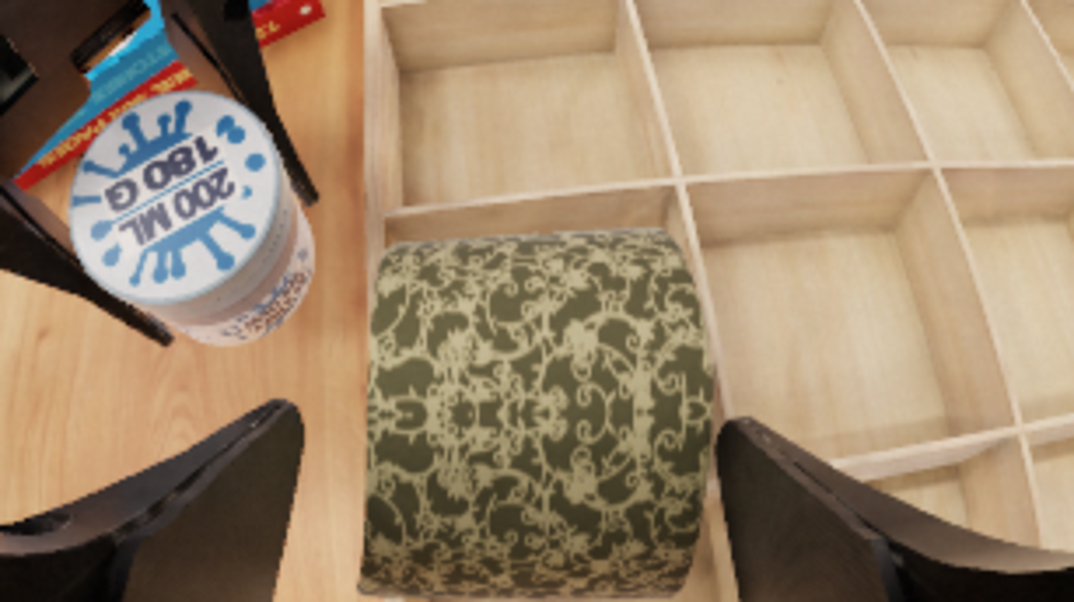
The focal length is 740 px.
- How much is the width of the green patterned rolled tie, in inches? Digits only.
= 2.7
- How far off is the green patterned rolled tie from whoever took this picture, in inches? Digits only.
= 5.6
